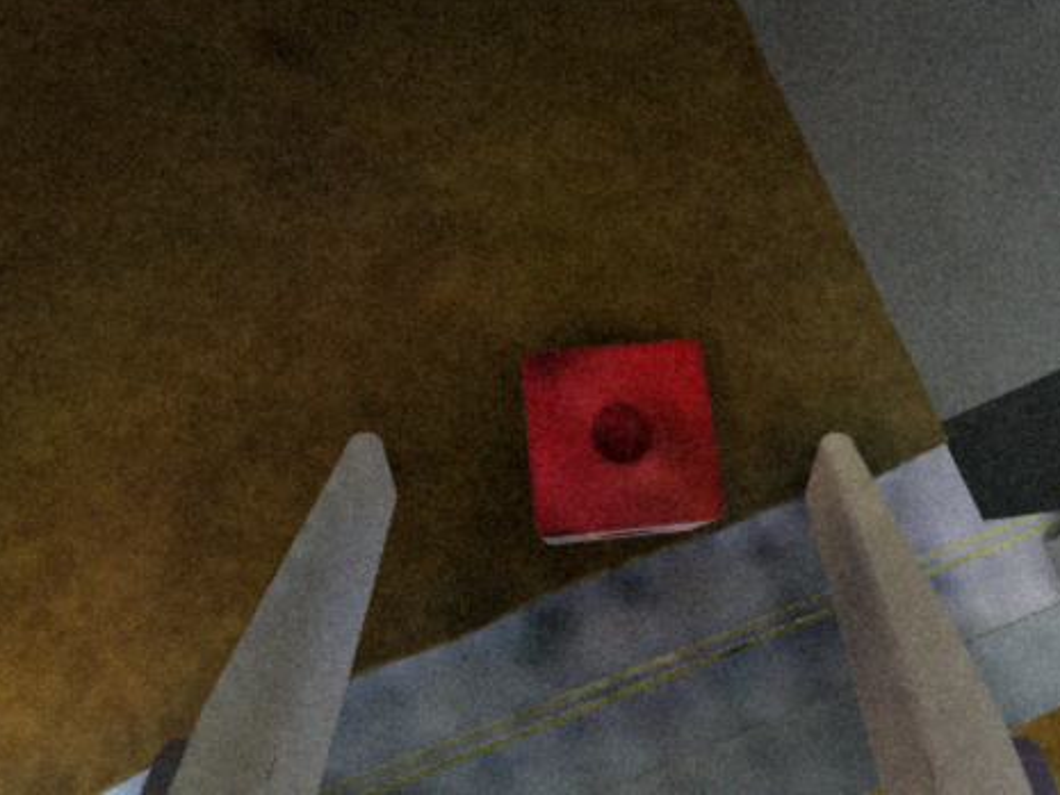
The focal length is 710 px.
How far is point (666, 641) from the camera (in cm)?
15.4
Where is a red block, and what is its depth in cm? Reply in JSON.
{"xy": [655, 427], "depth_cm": 12.9}
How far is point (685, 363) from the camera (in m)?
0.133
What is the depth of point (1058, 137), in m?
0.111
